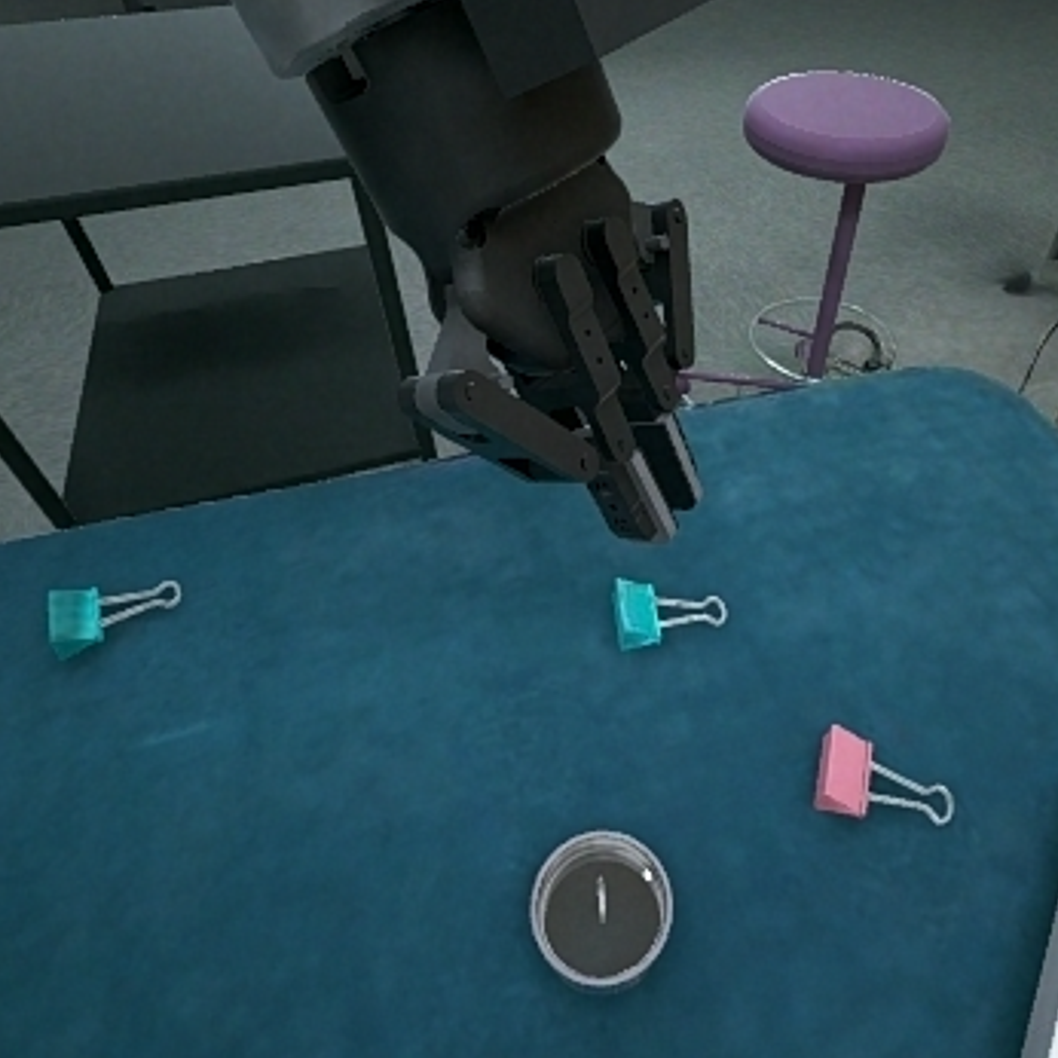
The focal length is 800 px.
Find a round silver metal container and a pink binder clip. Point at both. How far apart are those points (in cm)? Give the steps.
Round silver metal container: at (622, 894), depth ≈ 30.1 cm
Pink binder clip: at (845, 778), depth ≈ 32.9 cm
Gap across the image ≈ 9.8 cm
Depth gap = 32.9 - 30.1 = 2.8 cm
Total distance = √(gap across the image² + depth gap²) = √(9.8² + 2.8²) = 10.2 cm
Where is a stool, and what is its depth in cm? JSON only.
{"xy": [909, 129], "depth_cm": 110.4}
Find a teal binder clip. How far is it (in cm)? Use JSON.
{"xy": [634, 622], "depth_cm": 38.1}
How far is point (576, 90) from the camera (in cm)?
20.2
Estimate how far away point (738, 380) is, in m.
1.548
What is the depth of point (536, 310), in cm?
22.7
